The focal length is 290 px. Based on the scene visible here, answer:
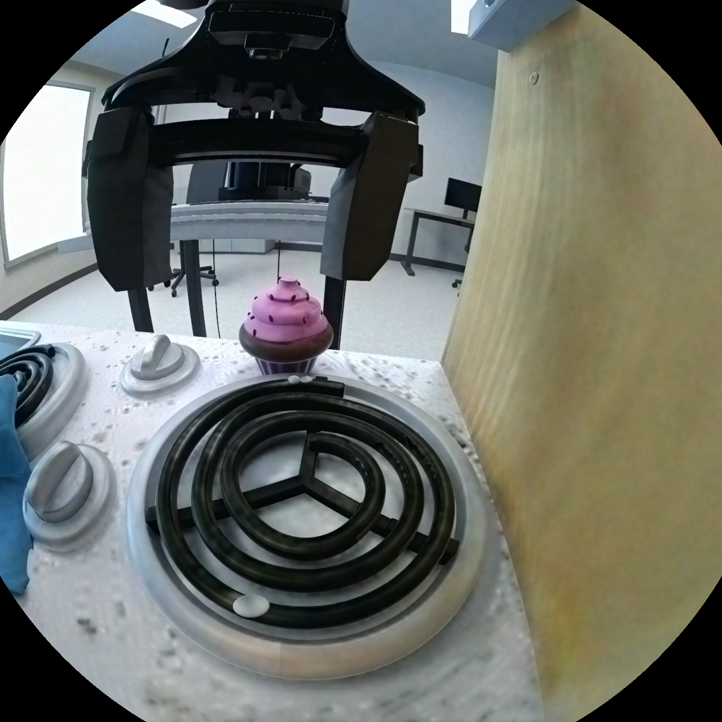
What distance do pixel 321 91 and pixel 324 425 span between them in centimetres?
11.7

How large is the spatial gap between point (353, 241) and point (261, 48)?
1.97 inches

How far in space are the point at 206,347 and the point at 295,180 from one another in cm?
31.5

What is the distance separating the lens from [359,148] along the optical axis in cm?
6.5

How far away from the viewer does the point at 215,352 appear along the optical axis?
6.82 inches

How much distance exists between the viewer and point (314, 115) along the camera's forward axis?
2.59 inches

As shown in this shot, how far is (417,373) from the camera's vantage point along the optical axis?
0.182 meters

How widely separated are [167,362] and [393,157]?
150mm

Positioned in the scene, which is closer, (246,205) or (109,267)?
(109,267)

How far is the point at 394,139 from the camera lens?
0.194 feet

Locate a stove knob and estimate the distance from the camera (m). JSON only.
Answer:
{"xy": [59, 481], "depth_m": 0.060}

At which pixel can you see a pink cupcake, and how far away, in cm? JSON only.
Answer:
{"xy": [290, 320], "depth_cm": 13.2}

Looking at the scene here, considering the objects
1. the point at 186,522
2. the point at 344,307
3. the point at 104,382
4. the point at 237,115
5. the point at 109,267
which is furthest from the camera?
the point at 344,307

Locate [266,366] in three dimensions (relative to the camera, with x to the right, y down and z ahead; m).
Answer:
(-0.050, 0.003, 0.146)

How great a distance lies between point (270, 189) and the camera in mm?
307

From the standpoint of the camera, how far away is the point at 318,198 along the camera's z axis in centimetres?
57.6

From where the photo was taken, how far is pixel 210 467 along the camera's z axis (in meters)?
0.082

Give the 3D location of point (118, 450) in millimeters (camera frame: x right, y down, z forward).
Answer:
(-109, 41, 94)

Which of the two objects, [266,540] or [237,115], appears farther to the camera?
[237,115]
